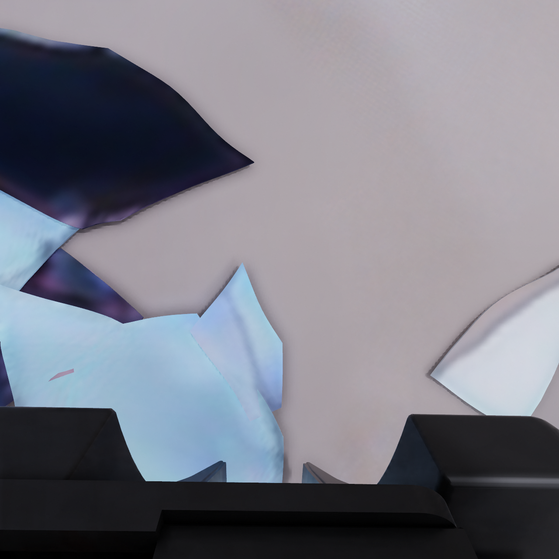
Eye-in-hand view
In the wrist camera image, what side-to-side and up-down translation aligns the tool tip with the point at (216, 174)? Reply in plain English.
Answer: I'd say 0.9 inches to the left and 4.1 inches up.
If the end effector should aim straight at the point at (517, 387), what in-plane move is needed? Reply in plain English.
Answer: Approximately 4.4 inches to the right and 0.7 inches up.
I'm aiming for the point at (134, 195): left or right from here? Reply in plain English.
Answer: It's left for the point at (134, 195).
With 1.3 inches more along my pointing direction, would I still be short of the point at (216, 174)?
Answer: yes
What is the forward (approach-axis) distance from the jaw tips to the point at (517, 387)? Reply in plain English.
Answer: 1.1 inches forward.
Would the jaws have to travel up or down in the wrist-cam image to be aimed directly at the point at (134, 195)? Reply in plain English.
Answer: Up, toward the point at (134, 195).
I need the approach-axis distance from the fingertips to the point at (134, 195). Reply in plain English.
Answer: 2.7 inches ahead.
